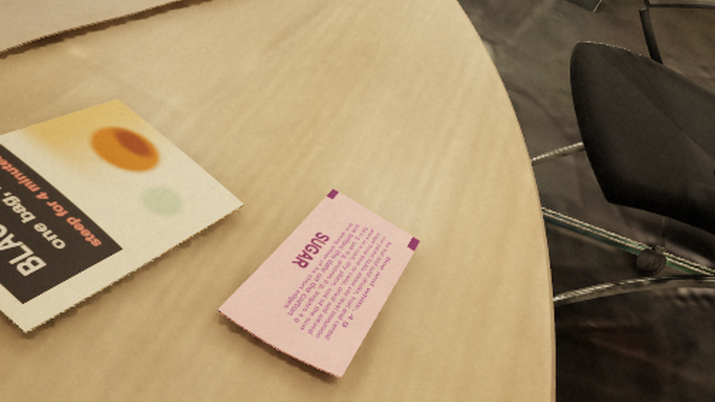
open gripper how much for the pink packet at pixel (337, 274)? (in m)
0.033 m.

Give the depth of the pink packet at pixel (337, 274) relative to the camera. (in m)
0.155 m.

